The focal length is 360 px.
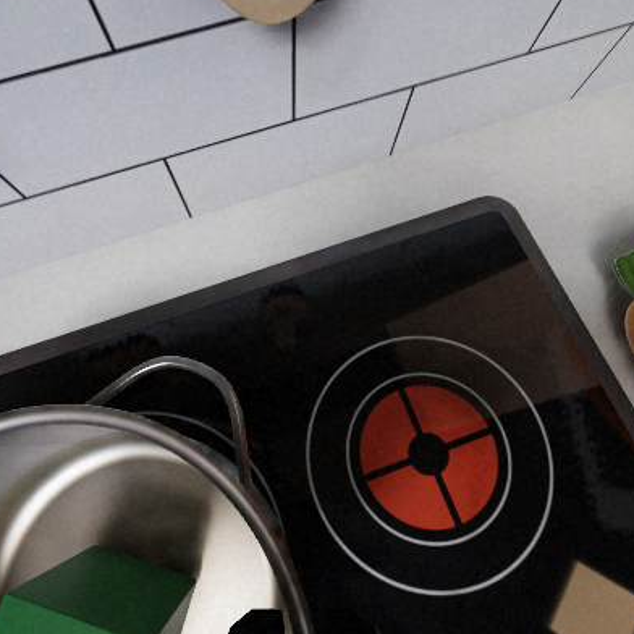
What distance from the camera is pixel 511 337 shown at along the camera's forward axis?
0.496ft

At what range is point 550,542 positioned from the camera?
0.128 meters

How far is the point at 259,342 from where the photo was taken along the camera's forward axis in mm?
143

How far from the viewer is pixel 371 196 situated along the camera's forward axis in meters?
0.173

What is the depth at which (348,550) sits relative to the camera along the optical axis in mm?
122

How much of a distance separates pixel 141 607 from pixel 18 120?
136mm

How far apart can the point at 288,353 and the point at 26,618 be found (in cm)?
10.3

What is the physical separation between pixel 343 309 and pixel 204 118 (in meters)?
0.084

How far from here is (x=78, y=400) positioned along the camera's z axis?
13.1 cm

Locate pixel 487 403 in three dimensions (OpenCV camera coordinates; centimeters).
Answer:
(6.4, 3.4, 14.2)

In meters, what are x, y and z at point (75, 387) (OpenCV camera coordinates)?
(-0.094, 0.028, 0.132)

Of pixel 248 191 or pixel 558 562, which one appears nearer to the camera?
pixel 558 562

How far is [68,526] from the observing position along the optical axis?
0.379ft

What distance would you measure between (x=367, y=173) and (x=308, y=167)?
0.100ft

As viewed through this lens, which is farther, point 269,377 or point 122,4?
point 269,377

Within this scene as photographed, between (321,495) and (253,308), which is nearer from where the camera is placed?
(321,495)

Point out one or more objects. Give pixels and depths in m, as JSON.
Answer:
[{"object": "green block", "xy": [110, 628], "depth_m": 0.076}]

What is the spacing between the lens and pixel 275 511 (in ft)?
0.407
